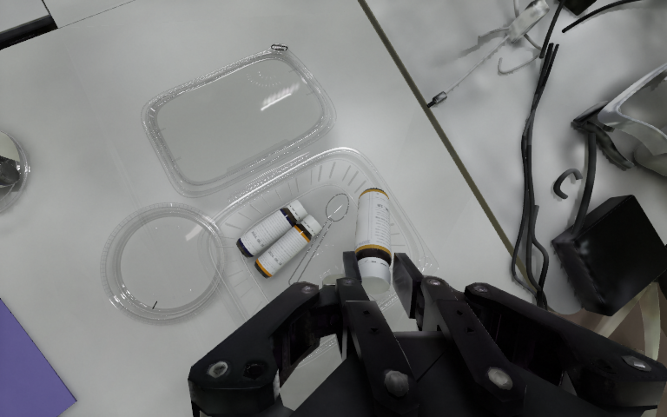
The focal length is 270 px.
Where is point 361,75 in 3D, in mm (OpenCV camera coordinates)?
(35, -167, 341)

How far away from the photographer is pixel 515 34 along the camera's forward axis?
358mm

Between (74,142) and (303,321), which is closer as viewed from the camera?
(303,321)

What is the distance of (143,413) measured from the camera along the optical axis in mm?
270

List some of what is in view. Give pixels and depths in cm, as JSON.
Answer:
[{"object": "power brick", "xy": [605, 258], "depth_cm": 31.8}, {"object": "clear round lid", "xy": [165, 279], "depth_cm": 28.3}, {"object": "bottle", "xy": [275, 254], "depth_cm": 27.8}, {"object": "headset", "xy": [651, 151], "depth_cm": 34.2}, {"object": "clear plastic container", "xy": [200, 155], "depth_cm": 27.7}]

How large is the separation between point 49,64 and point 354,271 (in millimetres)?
406

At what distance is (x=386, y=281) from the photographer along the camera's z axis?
15.6 cm

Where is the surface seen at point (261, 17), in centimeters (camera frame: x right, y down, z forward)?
(-8.8, -23.4, 33.4)

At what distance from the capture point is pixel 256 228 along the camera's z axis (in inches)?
11.07

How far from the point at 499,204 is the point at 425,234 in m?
0.107

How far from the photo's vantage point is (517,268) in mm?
335

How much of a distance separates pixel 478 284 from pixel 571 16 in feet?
1.619

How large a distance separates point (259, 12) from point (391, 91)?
0.621 ft

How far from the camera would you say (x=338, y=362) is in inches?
11.72

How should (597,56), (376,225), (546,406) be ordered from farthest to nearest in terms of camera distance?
(597,56) → (376,225) → (546,406)

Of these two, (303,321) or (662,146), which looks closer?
(303,321)

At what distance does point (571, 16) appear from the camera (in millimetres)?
390

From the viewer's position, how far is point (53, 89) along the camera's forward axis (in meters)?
0.295
